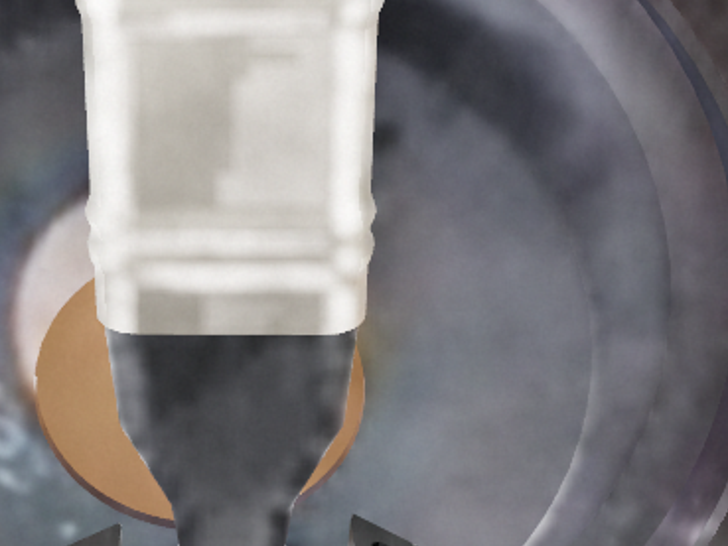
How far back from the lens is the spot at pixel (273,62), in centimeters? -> From the viewpoint of this photo, the spot at pixel (273,62) is 9.3 cm away.
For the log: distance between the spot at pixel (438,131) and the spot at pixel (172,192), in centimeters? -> Measured in 3D, the distance from the spot at pixel (438,131) to the spot at pixel (172,192) is 3.8 cm.
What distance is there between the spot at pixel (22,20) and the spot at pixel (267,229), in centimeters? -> The direct distance between the spot at pixel (22,20) and the spot at pixel (267,229) works out to 4.0 cm.
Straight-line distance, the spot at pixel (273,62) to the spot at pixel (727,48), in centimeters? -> A string stretched from the spot at pixel (273,62) to the spot at pixel (727,48) would measure 6.2 cm.
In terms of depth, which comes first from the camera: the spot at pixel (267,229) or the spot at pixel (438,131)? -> The spot at pixel (267,229) and the spot at pixel (438,131) differ in depth, and the closer of them is the spot at pixel (267,229).
